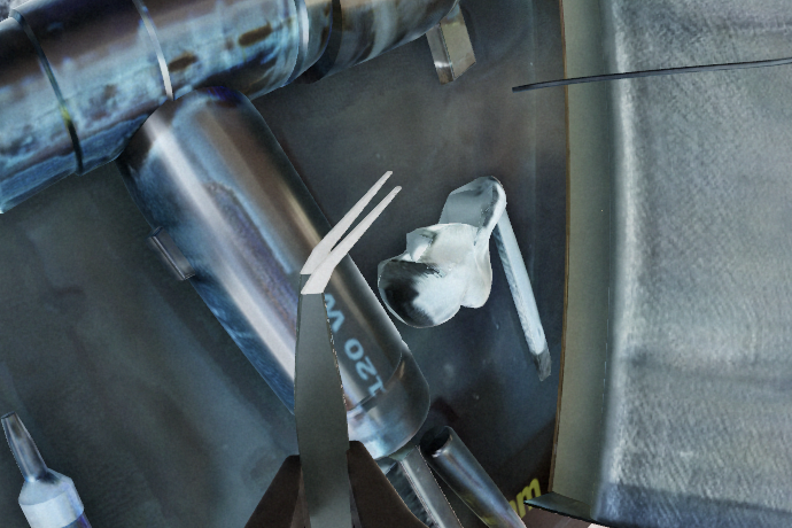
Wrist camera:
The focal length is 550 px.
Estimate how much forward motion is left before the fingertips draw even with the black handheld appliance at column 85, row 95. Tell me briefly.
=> About 0.033 metres.
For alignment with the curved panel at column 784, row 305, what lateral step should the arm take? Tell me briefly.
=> 0.172 metres right, more or less.
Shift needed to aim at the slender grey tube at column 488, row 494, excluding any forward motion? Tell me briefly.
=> 0.066 metres right and 0.096 metres down in the tool frame.
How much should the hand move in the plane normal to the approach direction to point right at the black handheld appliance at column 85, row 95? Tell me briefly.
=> The gripper should go 0.049 metres left and 0.074 metres up.
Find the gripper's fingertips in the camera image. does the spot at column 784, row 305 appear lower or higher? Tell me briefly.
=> The spot at column 784, row 305 is higher in the camera image.
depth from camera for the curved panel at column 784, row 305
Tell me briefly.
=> 0.171 metres, roughly.
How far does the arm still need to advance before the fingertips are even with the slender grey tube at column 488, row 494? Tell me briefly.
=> Approximately 0.073 metres.
